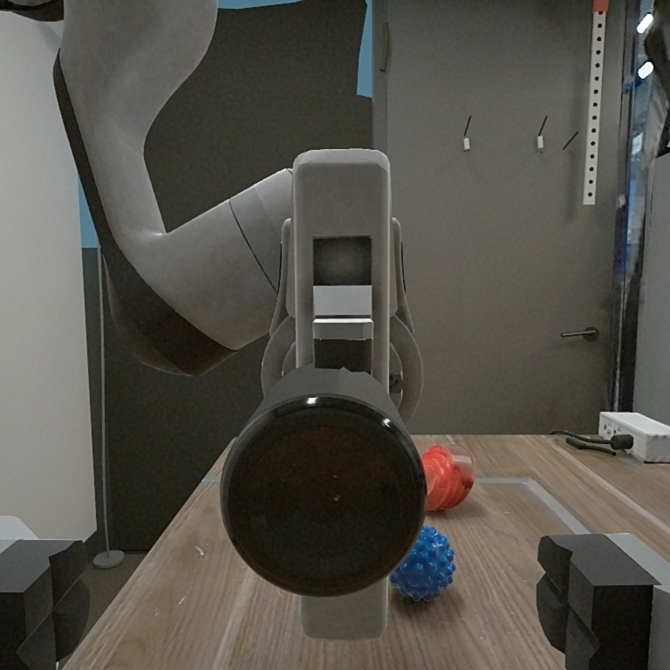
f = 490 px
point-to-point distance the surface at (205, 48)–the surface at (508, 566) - 53.7 centimeters.
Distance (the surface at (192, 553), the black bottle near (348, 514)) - 46.3 centimeters.
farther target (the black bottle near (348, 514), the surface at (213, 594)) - The surface at (213, 594).
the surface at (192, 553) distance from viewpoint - 50.5 centimeters.
